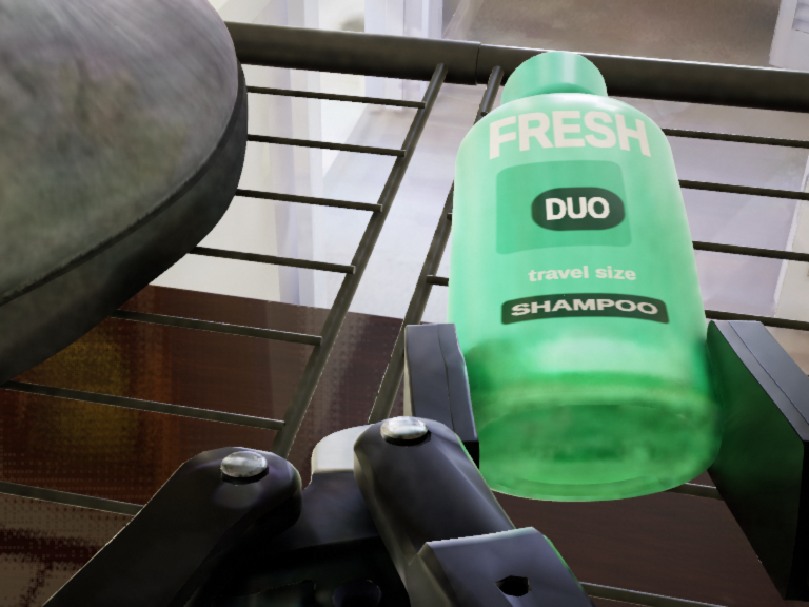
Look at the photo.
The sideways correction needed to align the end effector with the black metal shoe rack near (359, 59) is 3 centimetres to the left.
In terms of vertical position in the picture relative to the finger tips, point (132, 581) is further down.
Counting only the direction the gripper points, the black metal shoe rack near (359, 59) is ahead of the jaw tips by 24 centimetres.
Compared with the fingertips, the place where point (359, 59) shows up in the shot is higher.
